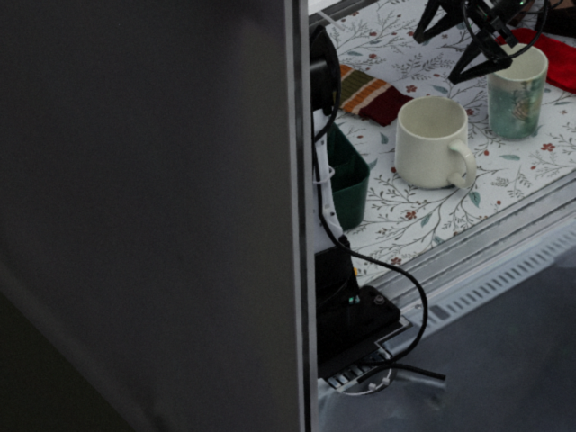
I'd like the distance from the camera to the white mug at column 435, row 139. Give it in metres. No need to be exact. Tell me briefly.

About 3.1 m.

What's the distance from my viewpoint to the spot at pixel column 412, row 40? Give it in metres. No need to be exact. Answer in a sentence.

I'd say 3.4 m.

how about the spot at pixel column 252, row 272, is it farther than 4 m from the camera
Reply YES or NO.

NO.

